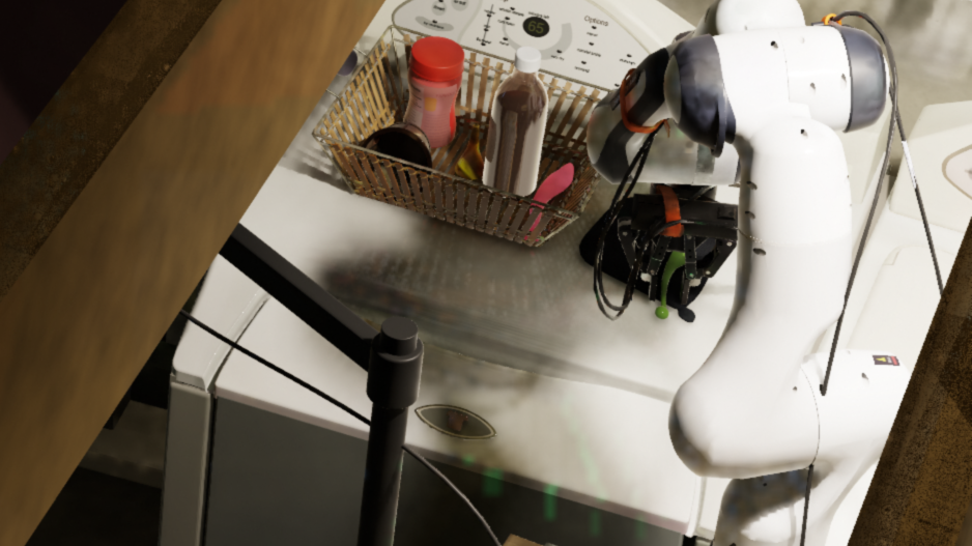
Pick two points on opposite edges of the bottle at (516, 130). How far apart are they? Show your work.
Real span ≈ 6.5 cm
Endpoints: (489, 126), (543, 135)
Span in the image = √((543 − 489)² + (135 − 126)²) = 55 px
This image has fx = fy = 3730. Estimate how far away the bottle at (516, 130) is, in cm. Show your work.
Depth = focal length × real span ÷ span in the image = 3730 × 6.5 ÷ 55 = 440.8 cm
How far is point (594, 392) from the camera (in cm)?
417.0
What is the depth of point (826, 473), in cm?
366.5
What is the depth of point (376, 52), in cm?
449.9
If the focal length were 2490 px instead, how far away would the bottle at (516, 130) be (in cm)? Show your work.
Depth = focal length × real span ÷ span in the image = 2490 × 6.5 ÷ 55 = 294.3 cm
